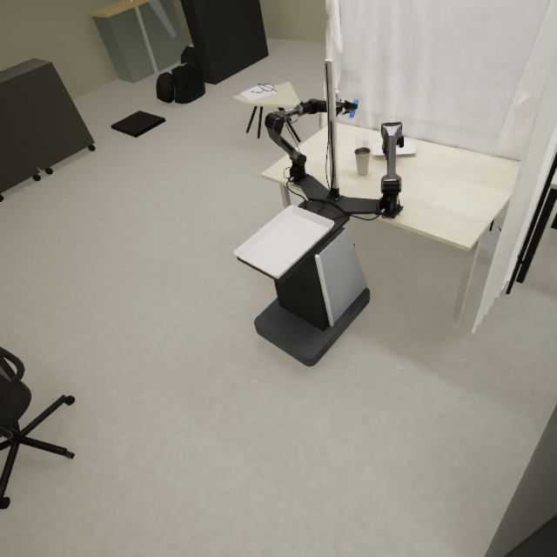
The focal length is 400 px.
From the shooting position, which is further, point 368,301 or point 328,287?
point 368,301

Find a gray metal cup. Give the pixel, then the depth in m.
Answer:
(362, 168), 2.300 m

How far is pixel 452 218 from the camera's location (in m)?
1.963

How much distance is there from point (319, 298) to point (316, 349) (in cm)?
32.9

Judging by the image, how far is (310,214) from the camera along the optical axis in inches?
82.34

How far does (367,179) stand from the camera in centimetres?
231.2

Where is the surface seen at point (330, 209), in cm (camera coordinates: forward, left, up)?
(214.5, -28.1, 37.5)

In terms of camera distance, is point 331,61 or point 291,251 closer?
point 331,61

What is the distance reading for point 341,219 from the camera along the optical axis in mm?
2075

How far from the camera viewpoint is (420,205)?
81.45 inches

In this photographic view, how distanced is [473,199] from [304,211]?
2.856 ft

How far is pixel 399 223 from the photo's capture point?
6.572 feet

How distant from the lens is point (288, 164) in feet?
8.484

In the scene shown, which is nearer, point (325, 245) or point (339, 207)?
point (325, 245)

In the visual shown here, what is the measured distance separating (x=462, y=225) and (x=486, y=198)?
253 mm

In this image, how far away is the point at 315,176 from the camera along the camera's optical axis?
2432 mm

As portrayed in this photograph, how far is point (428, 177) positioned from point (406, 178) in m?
0.117

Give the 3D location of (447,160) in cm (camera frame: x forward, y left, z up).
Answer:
(230.8, -98.7, 68.8)
